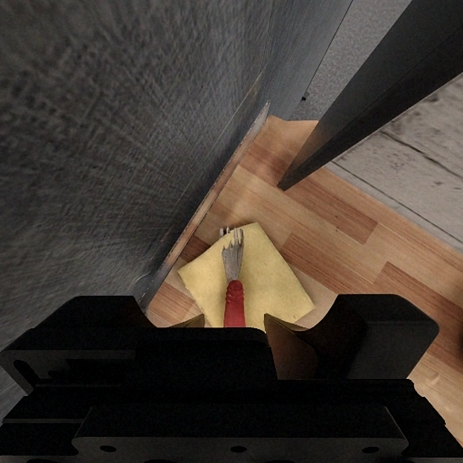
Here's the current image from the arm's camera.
The remaining forward travel before the fingers are even with the fork at column 231, row 258 is 0.038m.
Measured at the fingertips, my distance to the spot at pixel column 409, row 272 is 0.197m.
To bring the jaws onto the fork at column 231, row 258 vertically in the wrist view, the gripper should travel 0.041m up.
Relative to the camera, the spot at pixel column 254, row 243 sits at a depth of 0.170m.
